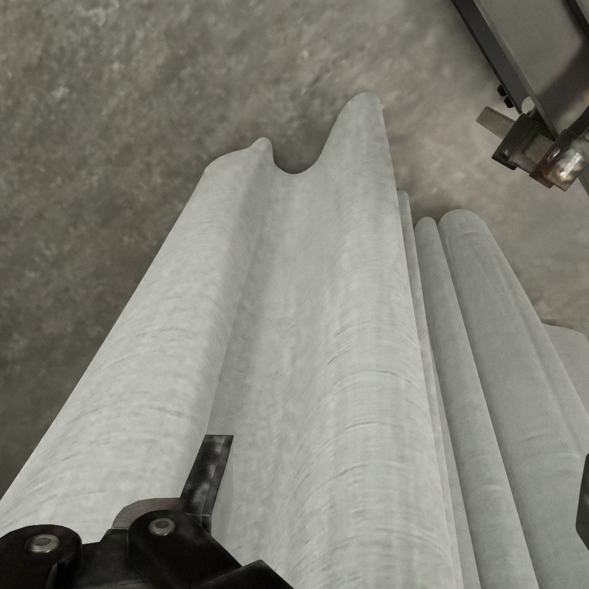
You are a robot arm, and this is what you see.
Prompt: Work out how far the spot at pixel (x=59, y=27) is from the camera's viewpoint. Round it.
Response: 124 cm

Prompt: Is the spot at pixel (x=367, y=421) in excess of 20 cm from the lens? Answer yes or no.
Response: yes

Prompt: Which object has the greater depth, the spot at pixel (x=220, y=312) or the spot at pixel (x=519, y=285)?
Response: the spot at pixel (x=519, y=285)

